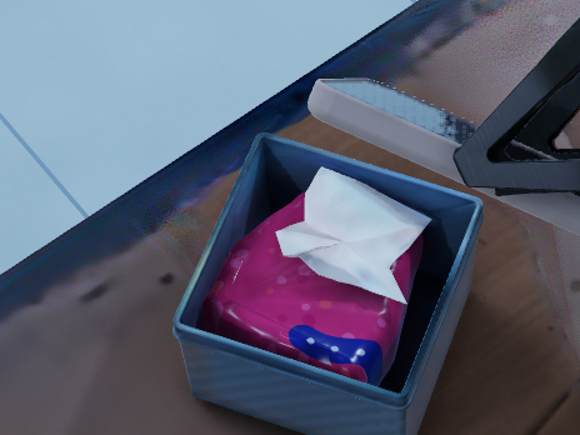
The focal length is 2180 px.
the smartphone @ (371, 120) range from camera - 64.4 cm
the spot at (499, 150) range from camera - 63.2 cm
the white tissue @ (368, 229) range from camera - 107.5 cm
the spot at (316, 343) range from camera - 105.0 cm
